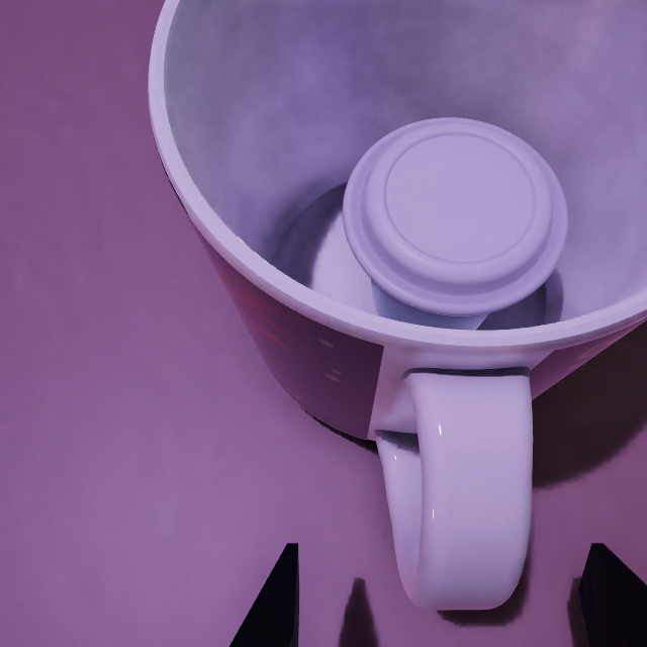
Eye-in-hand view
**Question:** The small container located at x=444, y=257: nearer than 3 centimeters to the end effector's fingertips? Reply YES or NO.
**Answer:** NO

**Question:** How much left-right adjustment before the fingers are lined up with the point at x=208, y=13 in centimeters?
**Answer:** left by 3.3 centimeters

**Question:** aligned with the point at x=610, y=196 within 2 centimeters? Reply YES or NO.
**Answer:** NO

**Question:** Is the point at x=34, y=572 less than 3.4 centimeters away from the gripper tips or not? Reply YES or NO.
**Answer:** NO

